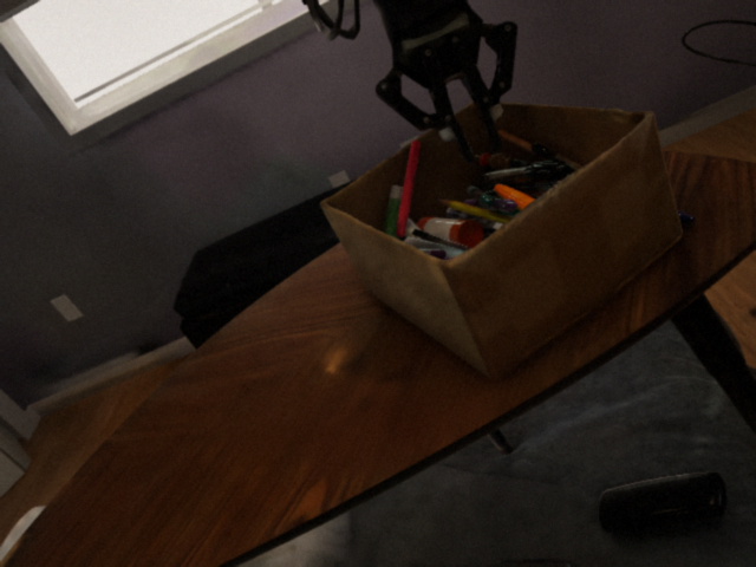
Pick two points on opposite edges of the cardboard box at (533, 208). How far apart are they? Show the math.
Physical size ≈ 25.7 cm
Endpoints: (387, 305), (657, 127)
Size in pixels = √((657 - 387)² + (305 - 127)²) = 323 px
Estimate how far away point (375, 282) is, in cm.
58.1
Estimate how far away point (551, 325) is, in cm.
44.9
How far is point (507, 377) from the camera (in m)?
0.45
